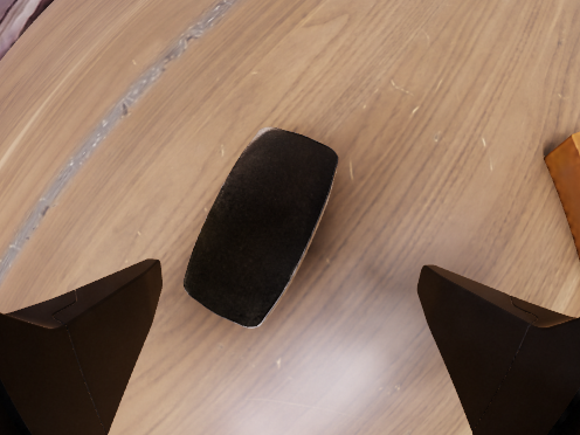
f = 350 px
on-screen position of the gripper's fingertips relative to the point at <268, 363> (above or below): above
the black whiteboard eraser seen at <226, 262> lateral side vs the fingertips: left
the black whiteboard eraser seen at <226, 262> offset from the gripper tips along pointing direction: 0.072m
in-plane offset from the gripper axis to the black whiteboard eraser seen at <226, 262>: left by 0.031m, down by 0.031m
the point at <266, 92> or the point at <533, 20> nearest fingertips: the point at <266, 92>
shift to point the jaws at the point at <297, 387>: right by 0.011m, down by 0.105m
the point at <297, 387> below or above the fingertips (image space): below
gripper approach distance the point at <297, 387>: 0.049m
